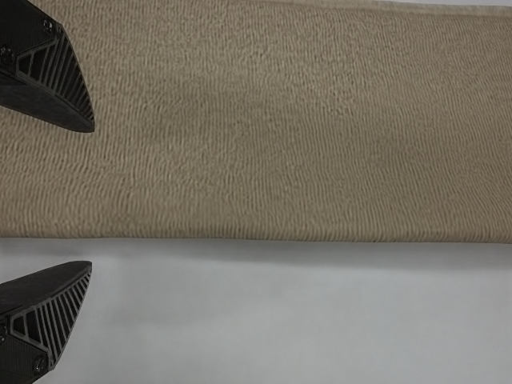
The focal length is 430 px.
* **Image vertical correction to aim the fingers at pixel (491, 242):** Down
* **nearest to tool tip (pixel (25, 135) vs pixel (227, 80)):** Pixel (25, 135)
* **hand lateral shift for pixel (491, 242):** 200 mm to the right
* **pixel (491, 242) distance from lens:** 224 mm
